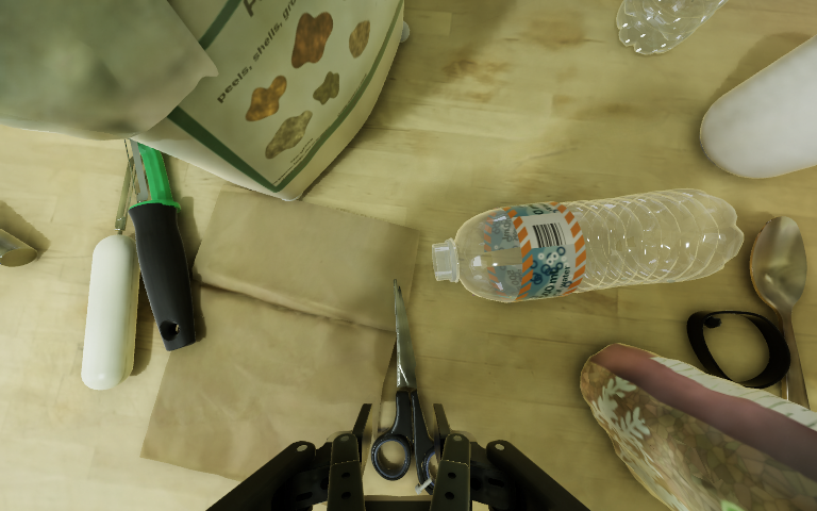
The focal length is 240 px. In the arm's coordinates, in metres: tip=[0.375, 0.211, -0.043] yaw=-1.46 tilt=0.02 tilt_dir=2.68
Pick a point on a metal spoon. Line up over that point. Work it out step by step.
Metal spoon: at (789, 263)
Going straight down, the gripper lands at: (403, 408)
Error right in the picture ≈ 0.297 m
Error up in the picture ≈ 0.106 m
Picture right, in the arm's axes = (cos(yaw), sin(yaw)) = (cos(-1.46), sin(-1.46)) = (0.111, -0.994)
Picture up, in the arm's axes = (-sin(yaw), cos(yaw)) = (0.994, 0.111)
Move = error right · picture right + error up · picture up = 0.297 · (0.111, -0.994) + 0.106 · (0.994, 0.111) = (0.138, -0.283) m
Target = tip + move = (0.375, 0.211) + (0.138, -0.283) = (0.513, -0.072) m
Distance to move = √(0.138² + (-0.283)²) = 0.315 m
Lined up before moving (within 0.02 m)? 0.315 ≥ 0.02, so no
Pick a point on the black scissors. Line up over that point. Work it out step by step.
Black scissors: at (424, 440)
Going straight down, the gripper lands at: (403, 408)
Error right in the picture ≈ 0.016 m
Error up in the picture ≈ -0.022 m
Picture right, in the arm's axes = (cos(yaw), sin(yaw)) = (cos(-1.46), sin(-1.46)) = (0.111, -0.994)
Picture up, in the arm's axes = (-sin(yaw), cos(yaw)) = (0.994, 0.111)
Move = error right · picture right + error up · picture up = 0.016 · (0.111, -0.994) + (-0.022) · (0.994, 0.111) = (-0.020, -0.018) m
Target = tip + move = (0.375, 0.211) + (-0.020, -0.018) = (0.355, 0.193) m
Distance to move = √((-0.020)² + (-0.018)²) = 0.027 m
Lined up before moving (within 0.02 m)? 0.027 ≥ 0.02, so no
